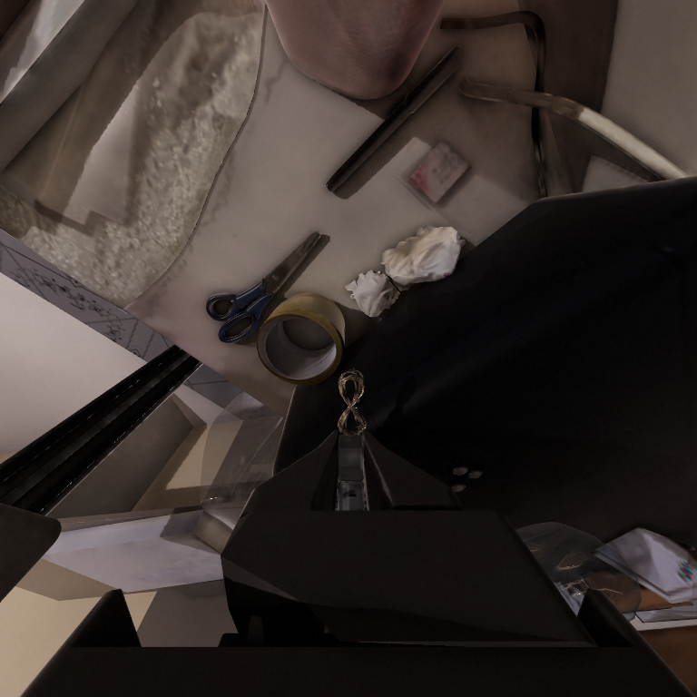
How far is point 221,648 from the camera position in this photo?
0.112 feet

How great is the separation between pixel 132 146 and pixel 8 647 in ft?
5.38

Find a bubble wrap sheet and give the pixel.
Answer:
(202,57)

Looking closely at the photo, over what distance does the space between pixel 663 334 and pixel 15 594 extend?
194.7 cm

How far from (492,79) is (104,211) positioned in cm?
38.2

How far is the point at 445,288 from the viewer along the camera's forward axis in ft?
0.66

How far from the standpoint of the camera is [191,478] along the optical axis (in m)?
1.17

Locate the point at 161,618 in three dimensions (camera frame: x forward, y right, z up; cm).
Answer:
(73.2, -64.5, -92.9)

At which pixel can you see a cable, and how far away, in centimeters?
(549, 103), 16.4 centimeters

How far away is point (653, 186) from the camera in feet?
0.40

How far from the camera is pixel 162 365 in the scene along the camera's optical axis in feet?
2.06

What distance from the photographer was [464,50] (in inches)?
6.86

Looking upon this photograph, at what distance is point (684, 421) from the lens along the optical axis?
0.15 meters

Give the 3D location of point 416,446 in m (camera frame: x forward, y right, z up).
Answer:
(0.159, 0.051, -0.074)

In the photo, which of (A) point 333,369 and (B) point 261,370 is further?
(B) point 261,370

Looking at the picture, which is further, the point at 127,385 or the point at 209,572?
the point at 209,572

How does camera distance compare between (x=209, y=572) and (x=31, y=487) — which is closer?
(x=31, y=487)

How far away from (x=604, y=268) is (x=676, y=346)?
6.7 cm

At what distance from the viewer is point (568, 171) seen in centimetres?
21.1

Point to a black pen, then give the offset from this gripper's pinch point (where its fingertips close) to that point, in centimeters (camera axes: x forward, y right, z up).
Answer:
[389,122], offset (5.0, 3.5, 25.4)

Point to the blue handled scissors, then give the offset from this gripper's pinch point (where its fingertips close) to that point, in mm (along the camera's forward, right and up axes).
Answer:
[273,280], offset (117, -90, 138)
